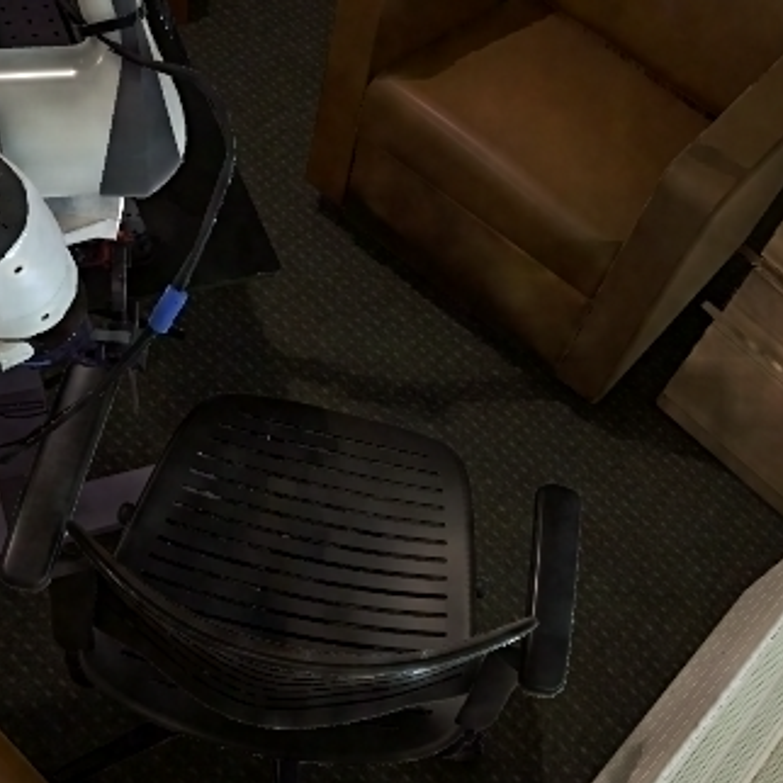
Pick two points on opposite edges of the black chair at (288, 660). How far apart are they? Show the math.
Physical span ≈ 58.7 cm
Opposite edges: (0, 559), (485, 729)
Span in pixels = sqrt((485 - 0)^2 + (729 - 559)^2) = 514 px
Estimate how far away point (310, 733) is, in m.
1.277
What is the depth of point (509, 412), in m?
2.155
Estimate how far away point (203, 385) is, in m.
2.007
